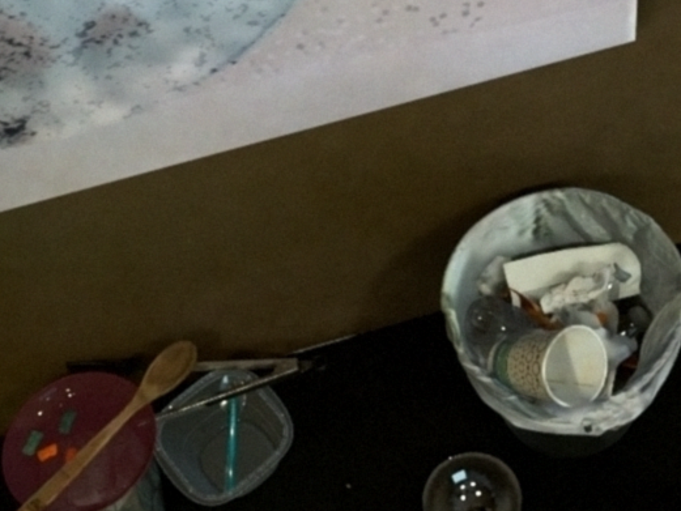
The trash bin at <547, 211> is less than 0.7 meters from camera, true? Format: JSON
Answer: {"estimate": false}
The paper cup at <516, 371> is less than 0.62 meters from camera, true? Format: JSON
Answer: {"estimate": false}
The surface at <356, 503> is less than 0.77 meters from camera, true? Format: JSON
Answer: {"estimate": false}
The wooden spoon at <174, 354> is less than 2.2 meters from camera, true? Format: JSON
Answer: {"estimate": true}
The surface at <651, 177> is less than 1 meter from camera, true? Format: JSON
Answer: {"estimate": false}
